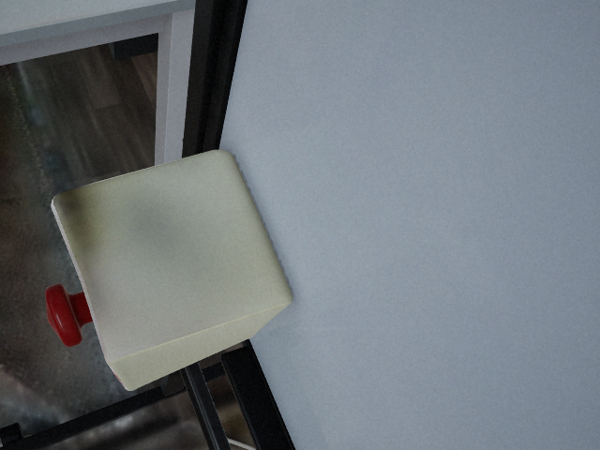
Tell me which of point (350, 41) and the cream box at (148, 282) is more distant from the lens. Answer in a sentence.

The cream box at (148, 282) is deeper.

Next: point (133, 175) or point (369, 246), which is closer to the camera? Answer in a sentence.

It's point (369, 246).

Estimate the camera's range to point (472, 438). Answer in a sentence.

The camera is 0.218 m from point (472, 438).

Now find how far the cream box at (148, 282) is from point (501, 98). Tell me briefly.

Best guess: 0.219 m.

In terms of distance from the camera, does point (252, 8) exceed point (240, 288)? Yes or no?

No

